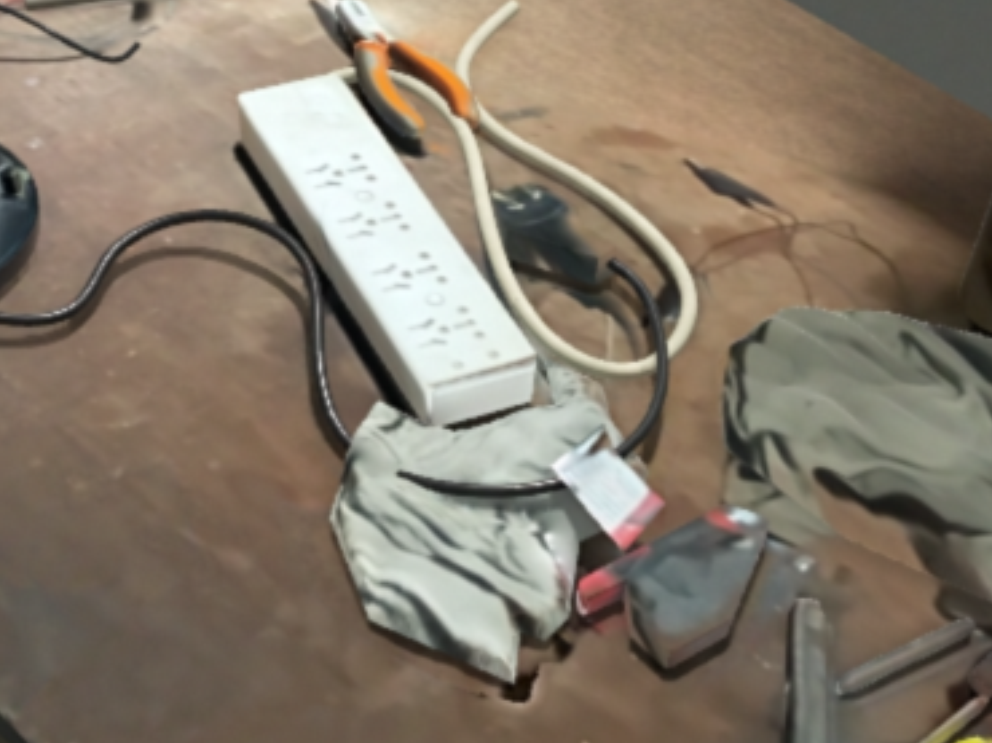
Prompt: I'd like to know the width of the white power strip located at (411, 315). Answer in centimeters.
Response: 6.6

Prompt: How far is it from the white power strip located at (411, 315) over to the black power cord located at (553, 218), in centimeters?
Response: 11.9

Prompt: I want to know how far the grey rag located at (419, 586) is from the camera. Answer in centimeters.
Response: 70.7

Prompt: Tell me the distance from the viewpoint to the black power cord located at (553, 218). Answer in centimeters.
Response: 87.7

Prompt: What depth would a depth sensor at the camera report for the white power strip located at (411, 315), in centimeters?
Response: 80.3

